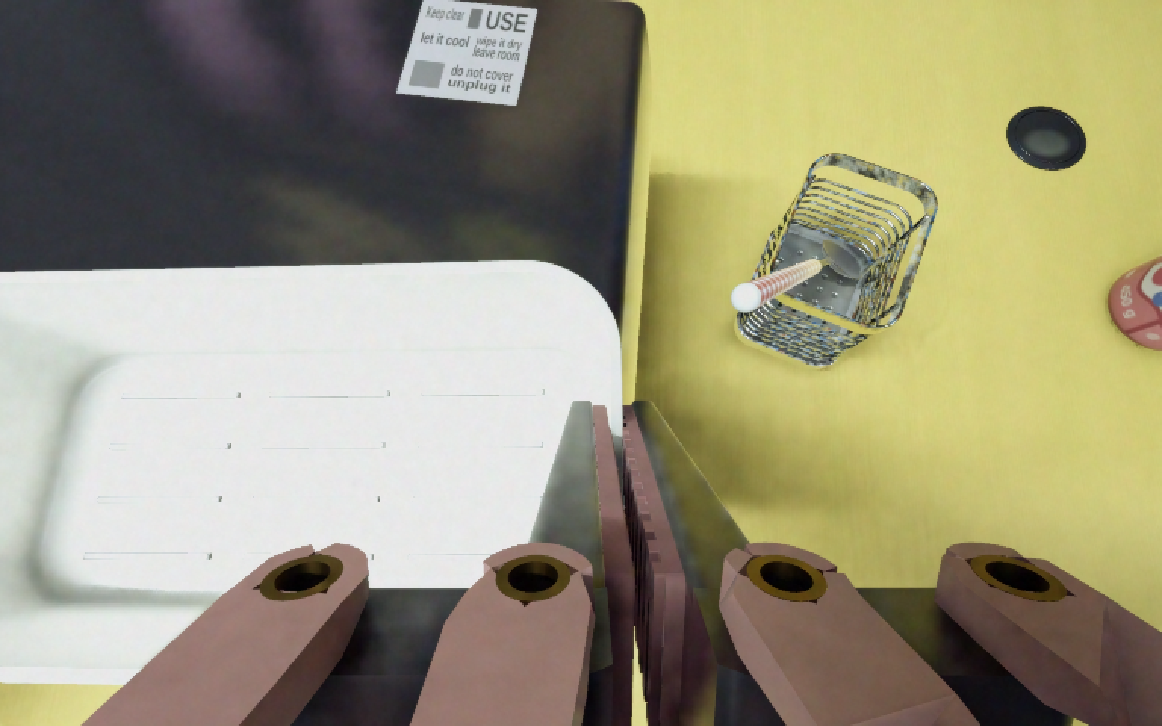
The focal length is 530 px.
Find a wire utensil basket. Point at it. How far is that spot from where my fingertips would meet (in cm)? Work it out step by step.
Where the fingertips would meet: pixel (612, 453), depth ≈ 10.6 cm
Wire utensil basket: pixel (820, 300), depth ≈ 38.7 cm
Forward = object depth − fingertip depth = 38.7 − 10.6 = 28.1 cm
Right of the fingertips ≈ 17.0 cm
Down from the fingertips ≈ -6.4 cm
Distance = √(forward² + right² + down²) = √(28.1² + 17.0² + (-6.4)²) = 33.5 cm
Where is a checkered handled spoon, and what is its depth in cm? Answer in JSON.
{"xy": [840, 257], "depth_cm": 38.5}
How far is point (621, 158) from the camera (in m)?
0.21
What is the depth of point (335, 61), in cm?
22.3
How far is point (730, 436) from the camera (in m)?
0.38
